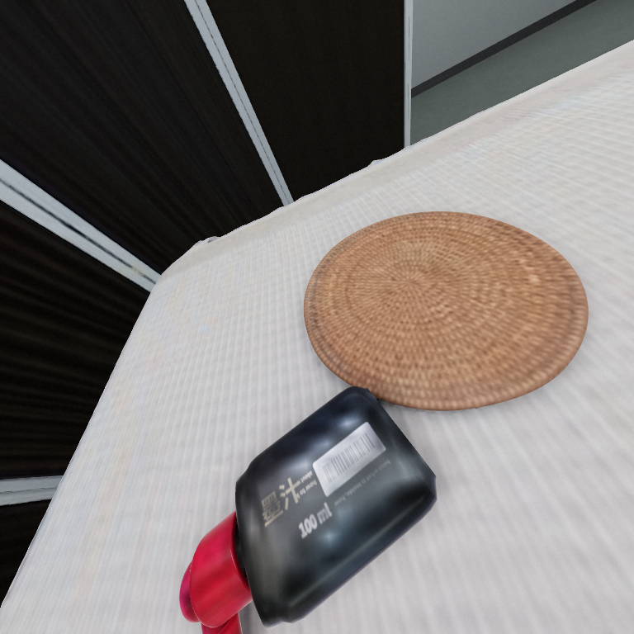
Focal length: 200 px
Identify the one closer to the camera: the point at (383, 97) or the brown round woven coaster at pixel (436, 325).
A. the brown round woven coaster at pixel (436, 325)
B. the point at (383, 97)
A

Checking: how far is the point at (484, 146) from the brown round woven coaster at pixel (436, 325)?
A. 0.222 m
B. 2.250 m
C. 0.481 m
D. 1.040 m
A

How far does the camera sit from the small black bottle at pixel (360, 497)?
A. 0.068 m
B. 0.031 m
A

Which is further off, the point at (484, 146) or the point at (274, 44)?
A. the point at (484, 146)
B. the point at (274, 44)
B

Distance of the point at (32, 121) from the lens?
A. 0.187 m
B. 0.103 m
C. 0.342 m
C

